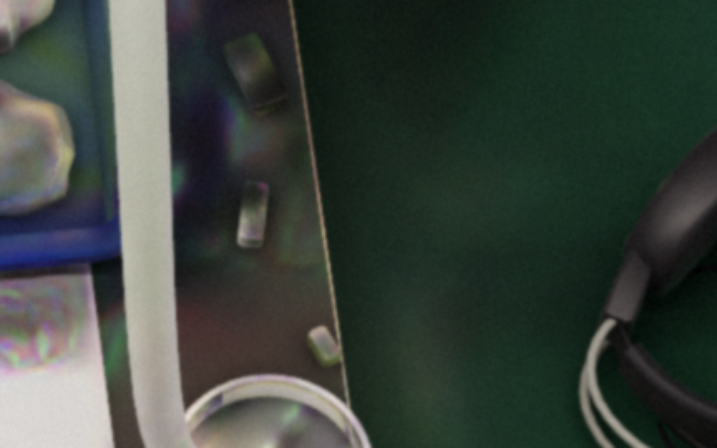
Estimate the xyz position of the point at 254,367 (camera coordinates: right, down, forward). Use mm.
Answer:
(-48, 66, 1855)

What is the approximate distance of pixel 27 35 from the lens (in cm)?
192.7

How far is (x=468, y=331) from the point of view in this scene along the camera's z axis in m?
1.943

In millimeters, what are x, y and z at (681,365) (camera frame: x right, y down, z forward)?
(155, 68, 1941)

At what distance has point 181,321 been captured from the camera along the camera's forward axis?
1.864m

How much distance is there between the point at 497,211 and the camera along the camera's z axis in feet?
6.476

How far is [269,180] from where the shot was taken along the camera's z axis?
1901mm

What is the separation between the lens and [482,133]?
78.50 inches

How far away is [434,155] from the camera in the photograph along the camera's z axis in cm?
198.7

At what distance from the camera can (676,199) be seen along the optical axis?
1897 millimetres

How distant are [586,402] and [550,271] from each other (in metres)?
0.078

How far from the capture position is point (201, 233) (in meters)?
1.886

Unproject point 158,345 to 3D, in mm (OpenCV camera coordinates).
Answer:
(-74, 45, 1479)
